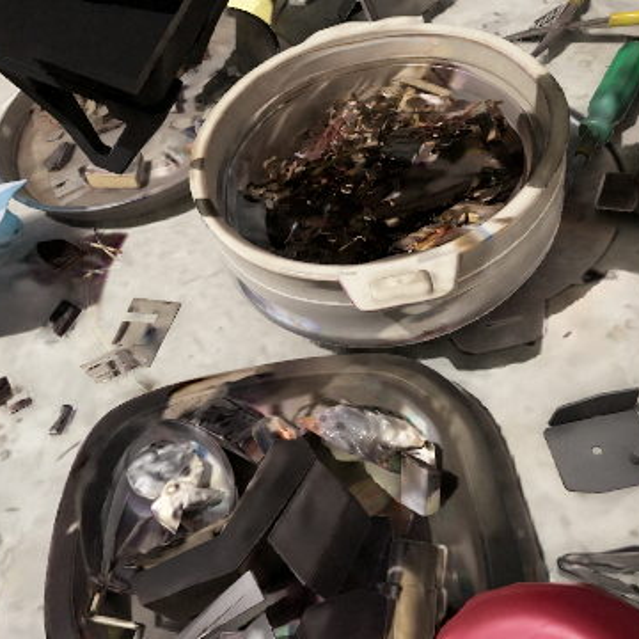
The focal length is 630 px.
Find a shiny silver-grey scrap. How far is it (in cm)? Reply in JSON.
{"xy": [366, 437], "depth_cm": 28.6}
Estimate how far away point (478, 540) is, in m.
0.252
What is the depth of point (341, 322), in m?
0.301
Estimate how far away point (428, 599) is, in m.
0.248
